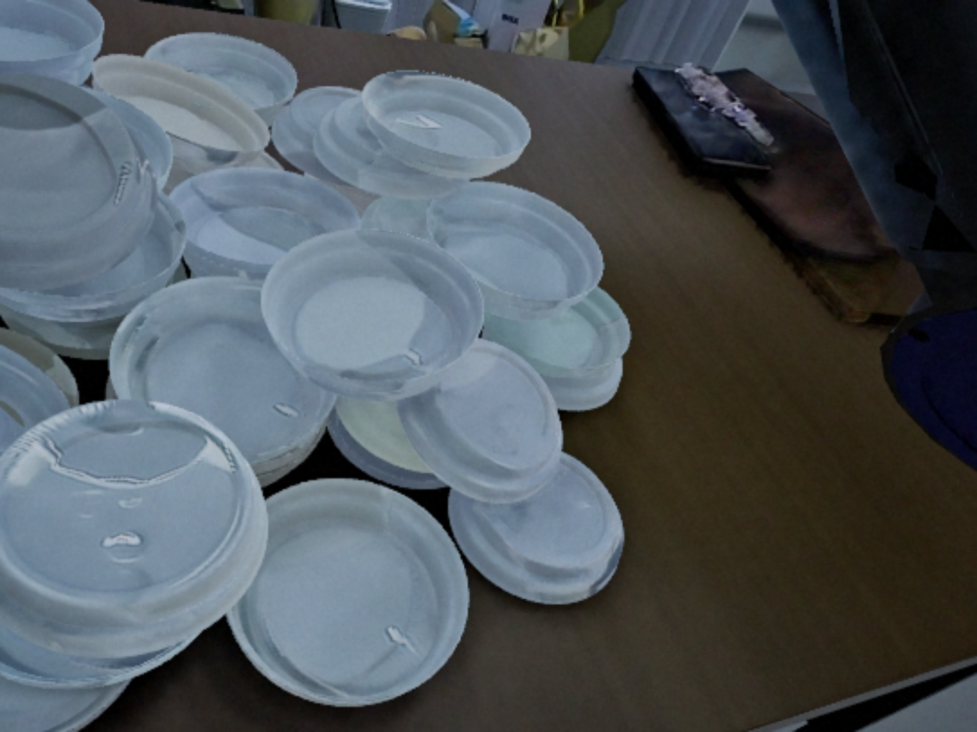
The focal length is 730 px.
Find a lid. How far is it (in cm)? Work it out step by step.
Location: (376, 283)
Opposite edges: (263, 314), (483, 314)
Size in the image = 483 - 263 = 220 px
Physical size ≈ 9.0 cm
Distance = focal length × physical size / size in the image = 730 × 9.0 / 220 = 29.9 cm
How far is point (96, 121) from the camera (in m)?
0.28
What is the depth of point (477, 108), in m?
0.38
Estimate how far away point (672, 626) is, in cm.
31.3
